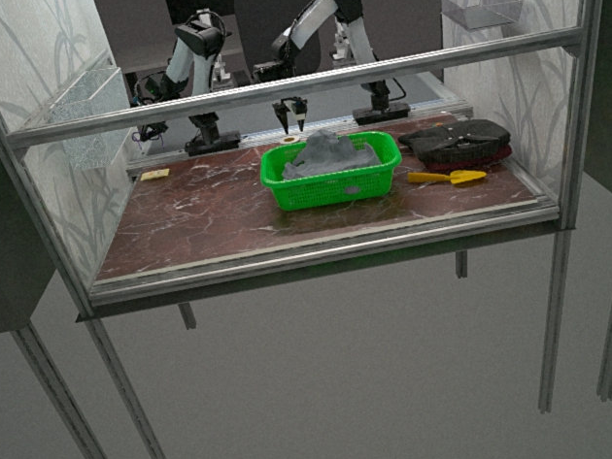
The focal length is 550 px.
1. Along the viewing direction, how far away is the white wire mesh basket at column 118, row 80, in m? Return JSON.
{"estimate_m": 1.64}
2. Of the two, the clear plastic tray at column 463, row 6 and point column 376, row 191, which is closest to the camera? Return JSON.
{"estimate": "point column 376, row 191"}
3. How much distance separates the camera from the green plastic basket at column 389, row 147, in m? Return JSON.
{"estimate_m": 1.56}
